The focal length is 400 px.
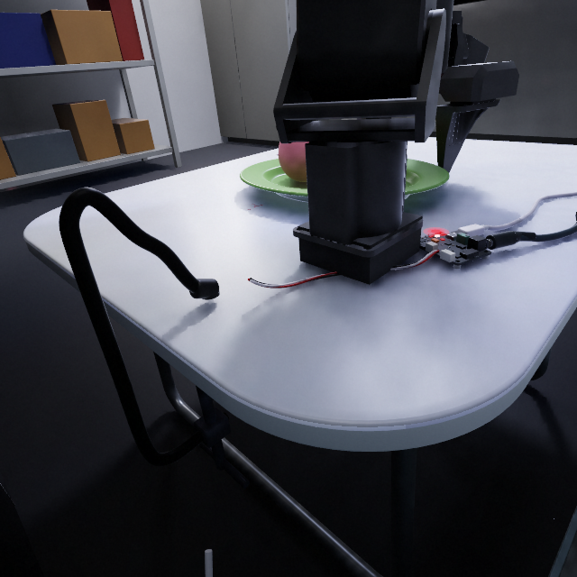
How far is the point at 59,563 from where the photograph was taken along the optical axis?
43.5 centimetres

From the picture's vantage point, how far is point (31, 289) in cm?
103.0

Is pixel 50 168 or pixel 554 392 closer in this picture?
pixel 554 392

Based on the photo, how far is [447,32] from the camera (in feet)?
1.229

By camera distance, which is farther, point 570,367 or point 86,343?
point 86,343

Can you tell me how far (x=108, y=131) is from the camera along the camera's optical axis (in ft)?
6.608

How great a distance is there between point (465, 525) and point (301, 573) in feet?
0.610

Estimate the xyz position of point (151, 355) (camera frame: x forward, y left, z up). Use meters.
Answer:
(0.747, 0.257, -0.126)

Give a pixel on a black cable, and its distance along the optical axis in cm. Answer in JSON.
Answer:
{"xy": [496, 241], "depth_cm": 26.6}

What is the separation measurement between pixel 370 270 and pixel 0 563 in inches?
11.89

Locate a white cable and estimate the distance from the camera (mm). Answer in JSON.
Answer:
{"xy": [480, 230], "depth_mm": 292}

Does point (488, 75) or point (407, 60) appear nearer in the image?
point (407, 60)

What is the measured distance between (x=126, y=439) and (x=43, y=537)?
0.144 metres

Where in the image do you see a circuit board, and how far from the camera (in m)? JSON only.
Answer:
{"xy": [465, 250], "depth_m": 0.267}

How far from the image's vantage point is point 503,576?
15.43 inches

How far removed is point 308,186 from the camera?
0.801 feet

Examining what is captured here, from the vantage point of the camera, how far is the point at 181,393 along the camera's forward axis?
65.2cm

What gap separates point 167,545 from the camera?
44.3 centimetres

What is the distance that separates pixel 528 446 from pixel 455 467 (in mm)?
105

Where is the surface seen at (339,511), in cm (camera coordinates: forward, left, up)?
(46.1, -5.9, -25.8)
